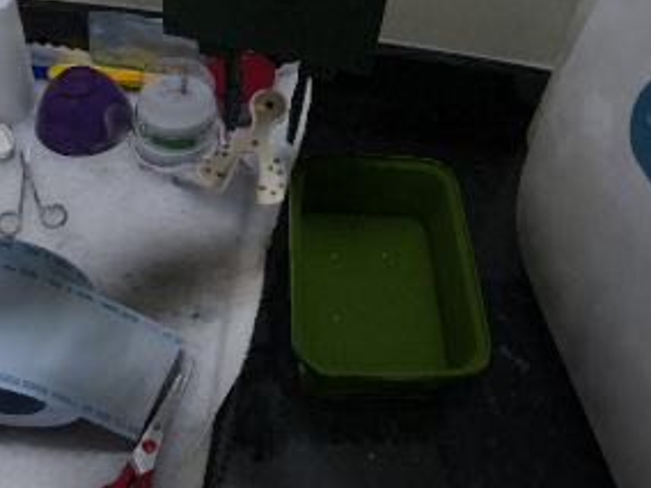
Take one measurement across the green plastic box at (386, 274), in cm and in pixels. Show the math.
Physical span ≈ 15.3 cm
Opposite edges: (291, 274), (476, 274)
Apparent span = 476 − 291 = 185 px
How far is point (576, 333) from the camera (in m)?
0.505
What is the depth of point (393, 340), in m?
0.587
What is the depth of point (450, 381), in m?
0.524
